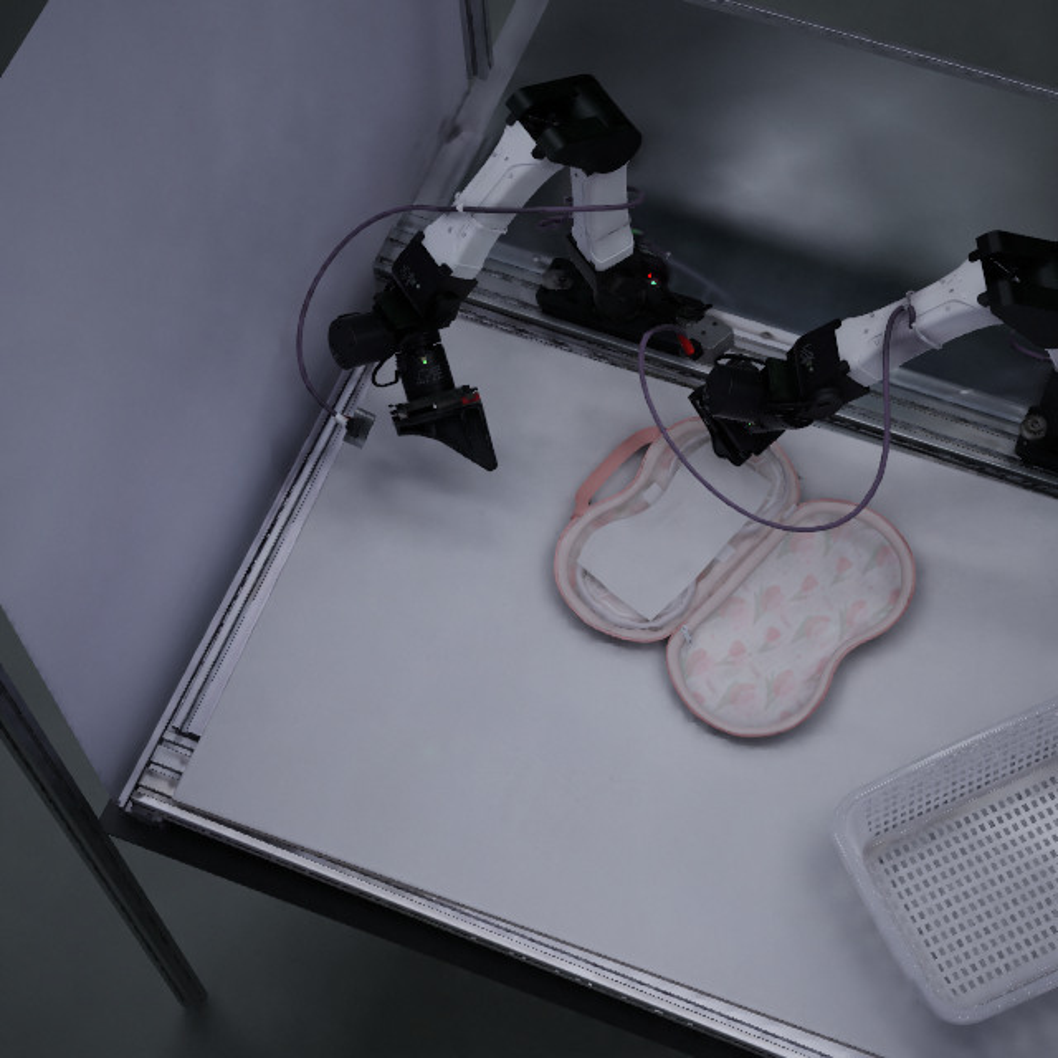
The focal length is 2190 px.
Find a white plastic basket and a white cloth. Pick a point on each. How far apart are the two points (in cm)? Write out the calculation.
White plastic basket: pixel (848, 830), depth ≈ 229.2 cm
White cloth: pixel (627, 559), depth ≈ 251.3 cm
Difference in the image plane ≈ 35.8 cm
Depth difference = 251.3 - 229.2 = 22.1 cm
Total distance = sqrt(difference in the image plane^2 + depth difference^2) = sqrt(35.8^2 + 22.1^2) = 42.1 cm
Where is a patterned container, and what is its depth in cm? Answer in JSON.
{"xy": [723, 650], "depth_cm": 248.0}
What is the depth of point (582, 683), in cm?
247.8
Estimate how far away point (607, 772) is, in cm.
242.7
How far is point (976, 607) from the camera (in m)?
2.500
